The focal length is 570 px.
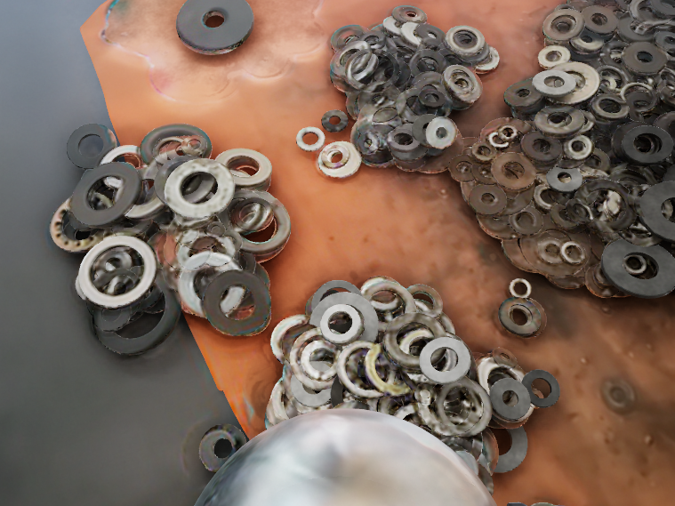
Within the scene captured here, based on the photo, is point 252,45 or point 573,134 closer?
point 573,134

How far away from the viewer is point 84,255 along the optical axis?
213 mm

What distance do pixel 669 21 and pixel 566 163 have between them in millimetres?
91

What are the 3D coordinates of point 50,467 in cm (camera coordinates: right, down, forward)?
(-9.2, 6.9, 18.1)

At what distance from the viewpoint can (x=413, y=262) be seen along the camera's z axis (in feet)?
0.680

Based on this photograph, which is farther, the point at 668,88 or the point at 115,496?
the point at 668,88

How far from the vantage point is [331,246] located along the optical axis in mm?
210

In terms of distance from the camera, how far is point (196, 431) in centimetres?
18.5

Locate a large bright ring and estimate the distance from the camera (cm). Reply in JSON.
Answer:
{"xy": [98, 295], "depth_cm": 19.5}

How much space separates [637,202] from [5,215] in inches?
9.38

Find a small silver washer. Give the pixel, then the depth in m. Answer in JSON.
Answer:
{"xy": [310, 129], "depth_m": 0.230}

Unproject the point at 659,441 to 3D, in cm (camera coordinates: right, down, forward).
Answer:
(10.3, 6.0, 18.1)

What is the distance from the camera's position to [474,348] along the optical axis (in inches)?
7.62

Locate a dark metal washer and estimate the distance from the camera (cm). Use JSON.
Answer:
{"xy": [397, 68], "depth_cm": 23.2}

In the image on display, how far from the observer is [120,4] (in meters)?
0.266

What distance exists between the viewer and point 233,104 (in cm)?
24.0

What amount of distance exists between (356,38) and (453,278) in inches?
4.59

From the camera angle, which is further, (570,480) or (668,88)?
(668,88)

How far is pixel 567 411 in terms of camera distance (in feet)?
0.607

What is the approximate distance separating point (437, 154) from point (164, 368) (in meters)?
0.130
